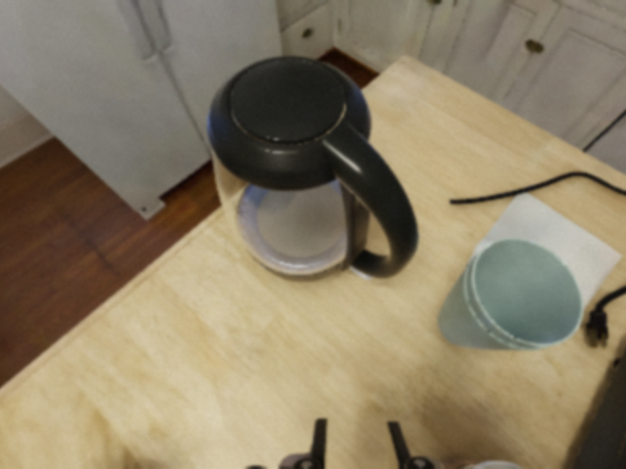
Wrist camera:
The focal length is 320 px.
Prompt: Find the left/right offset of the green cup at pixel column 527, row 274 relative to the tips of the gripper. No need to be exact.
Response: Right 17 cm

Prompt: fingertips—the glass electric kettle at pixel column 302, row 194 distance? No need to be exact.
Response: Approx. 16 cm

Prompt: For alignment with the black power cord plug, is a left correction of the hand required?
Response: Nope

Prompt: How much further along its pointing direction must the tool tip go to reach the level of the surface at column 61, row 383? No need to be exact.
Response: Approx. 17 cm

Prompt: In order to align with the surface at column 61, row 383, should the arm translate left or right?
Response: Left

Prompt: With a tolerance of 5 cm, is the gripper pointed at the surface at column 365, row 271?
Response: Nope

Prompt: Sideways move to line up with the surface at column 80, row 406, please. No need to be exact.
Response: Left 28 cm

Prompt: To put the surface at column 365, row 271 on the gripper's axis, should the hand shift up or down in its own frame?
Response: Up

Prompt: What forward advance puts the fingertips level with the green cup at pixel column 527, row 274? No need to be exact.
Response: Approx. 12 cm

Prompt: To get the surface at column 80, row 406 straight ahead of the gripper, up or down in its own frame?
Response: Down

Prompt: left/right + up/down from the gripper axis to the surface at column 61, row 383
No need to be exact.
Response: Left 30 cm; down 4 cm

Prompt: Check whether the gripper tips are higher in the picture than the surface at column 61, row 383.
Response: Nope

